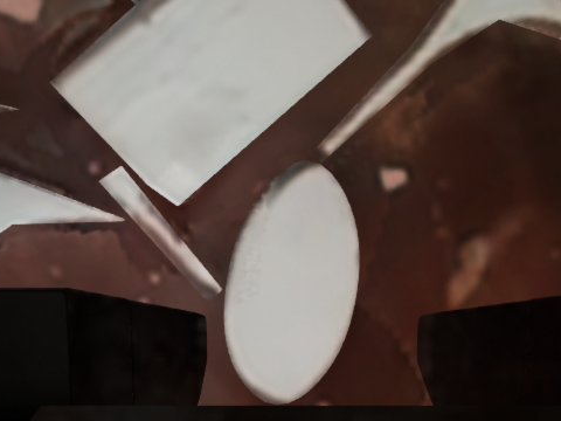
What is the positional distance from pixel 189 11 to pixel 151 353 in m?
0.075

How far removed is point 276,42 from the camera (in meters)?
0.144

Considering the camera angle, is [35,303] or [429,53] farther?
[429,53]

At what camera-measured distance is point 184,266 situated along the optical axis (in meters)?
0.151

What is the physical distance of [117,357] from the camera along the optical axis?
0.090 metres

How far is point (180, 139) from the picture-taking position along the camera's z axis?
0.146 m

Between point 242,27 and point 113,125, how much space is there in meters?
0.034

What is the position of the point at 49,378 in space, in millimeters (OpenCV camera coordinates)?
(-26, 19, 76)

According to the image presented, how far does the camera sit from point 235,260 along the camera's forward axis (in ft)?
0.490

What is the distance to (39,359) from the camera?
0.075 metres

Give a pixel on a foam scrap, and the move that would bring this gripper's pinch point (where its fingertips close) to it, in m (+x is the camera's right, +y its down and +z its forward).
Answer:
(6,199), offset (-0.066, -0.029, 0.000)

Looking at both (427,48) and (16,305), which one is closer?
(16,305)

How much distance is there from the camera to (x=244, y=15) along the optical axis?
14.3 centimetres

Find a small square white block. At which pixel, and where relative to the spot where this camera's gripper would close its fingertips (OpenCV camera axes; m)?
[234,69], offset (-0.017, -0.057, -0.003)

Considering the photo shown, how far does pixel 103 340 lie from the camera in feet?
0.279

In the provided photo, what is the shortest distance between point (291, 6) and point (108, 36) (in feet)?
0.129

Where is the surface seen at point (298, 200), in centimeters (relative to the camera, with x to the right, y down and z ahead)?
(0.4, -0.2, 14.8)

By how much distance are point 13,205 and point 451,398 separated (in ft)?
0.325
